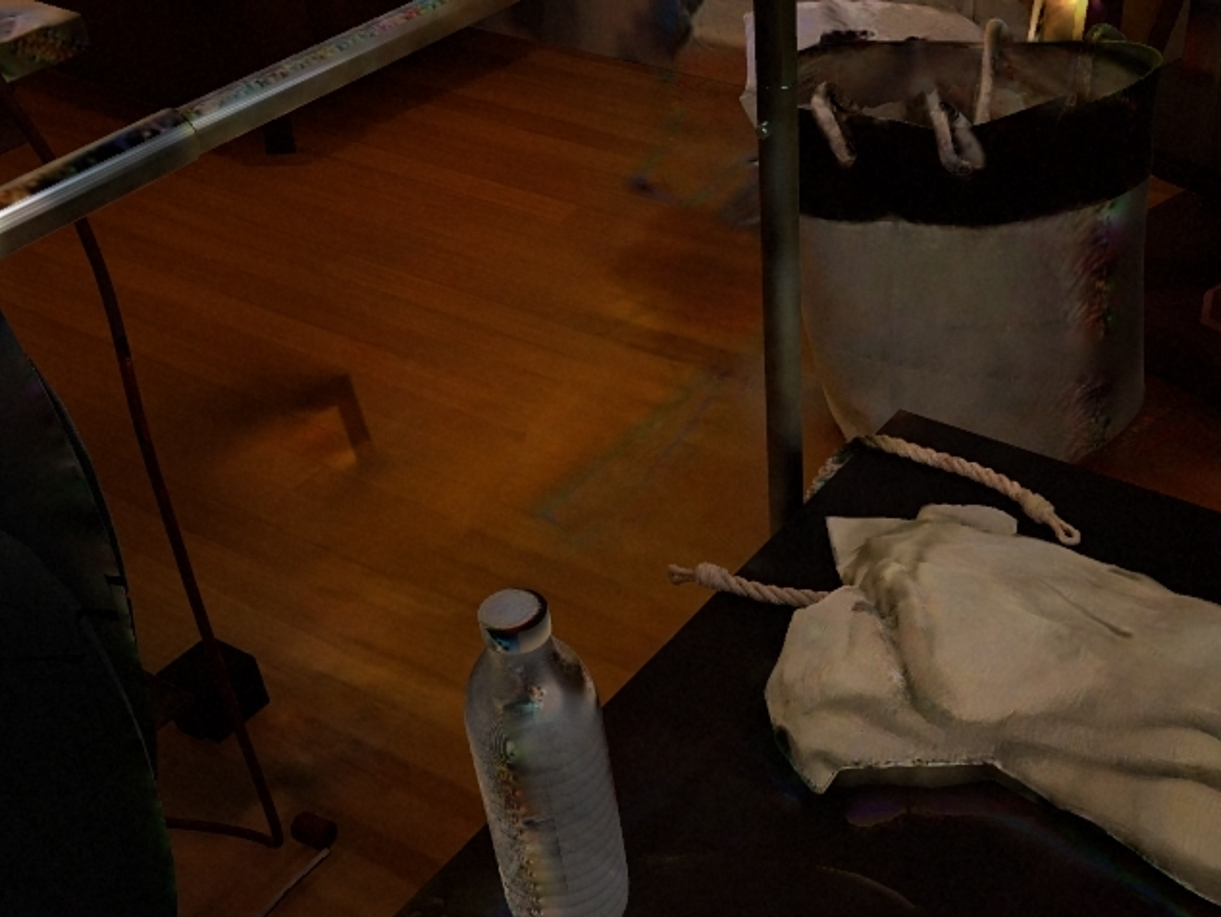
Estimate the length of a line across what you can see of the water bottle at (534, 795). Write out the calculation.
Real size ≈ 6.1 cm
Endpoints: (483, 806), (612, 779)
Size in pixels = √((612 − 483)² + (806 − 779)²) = 132 px
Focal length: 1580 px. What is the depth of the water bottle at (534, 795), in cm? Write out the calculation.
Depth = focal length × real size / size in pixels = 1580 × 6.1 / 132 = 73.0 cm
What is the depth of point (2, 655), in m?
0.598
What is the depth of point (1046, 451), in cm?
182.6
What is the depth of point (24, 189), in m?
0.524
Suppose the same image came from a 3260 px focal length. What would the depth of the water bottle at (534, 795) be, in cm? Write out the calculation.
Depth = focal length × real size / size in pixels = 3260 × 6.1 / 132 = 150.7 cm
